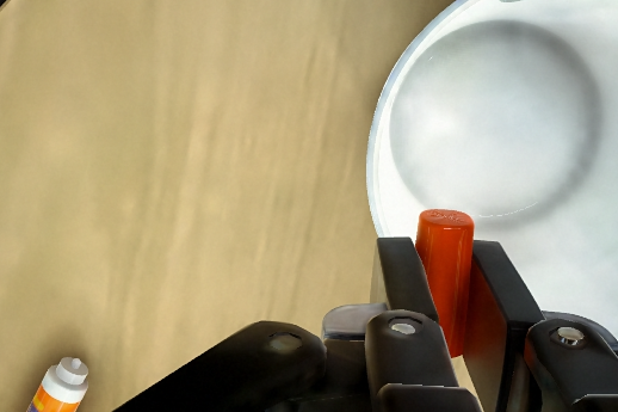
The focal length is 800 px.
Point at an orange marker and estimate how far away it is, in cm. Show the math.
Position in the image: (70, 377)
Edges: (43, 380), (80, 399)
Span in the image = sqrt((80 - 43)^2 + (399 - 380)^2) = 42 px
Physical span: about 1.5 cm
Depth = focal length * physical span / span in the image = 800 * 1.5 / 42 = 28.6 cm
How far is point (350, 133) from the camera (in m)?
0.277
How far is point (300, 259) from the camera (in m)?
0.288
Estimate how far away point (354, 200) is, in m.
0.282
